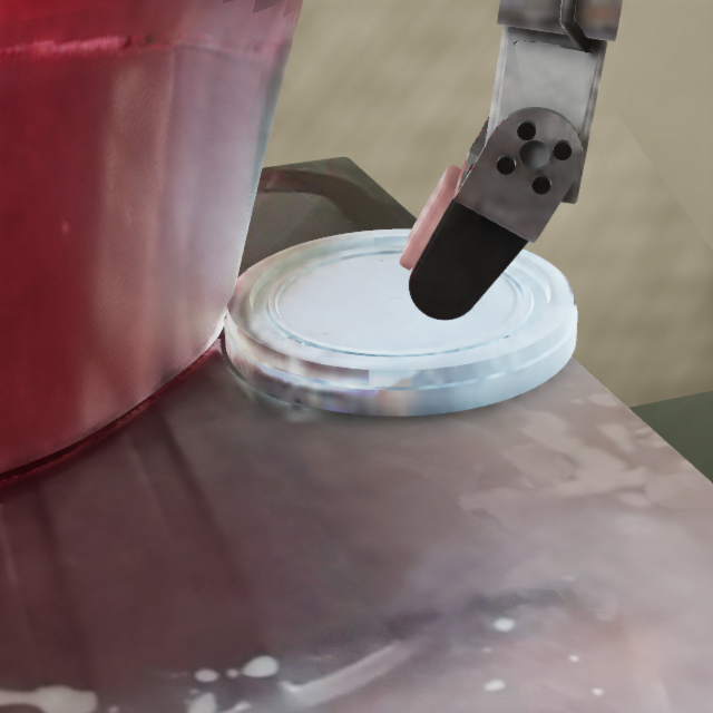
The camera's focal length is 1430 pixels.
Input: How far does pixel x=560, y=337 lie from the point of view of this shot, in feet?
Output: 2.0
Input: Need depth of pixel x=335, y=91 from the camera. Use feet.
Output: 6.7
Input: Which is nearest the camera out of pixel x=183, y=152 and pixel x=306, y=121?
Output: pixel x=183, y=152
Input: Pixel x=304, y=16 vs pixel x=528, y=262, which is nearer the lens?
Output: pixel x=528, y=262
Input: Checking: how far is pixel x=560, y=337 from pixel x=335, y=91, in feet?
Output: 4.9
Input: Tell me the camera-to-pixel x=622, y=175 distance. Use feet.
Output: 7.4
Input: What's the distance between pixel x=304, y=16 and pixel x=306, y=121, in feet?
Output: 0.5
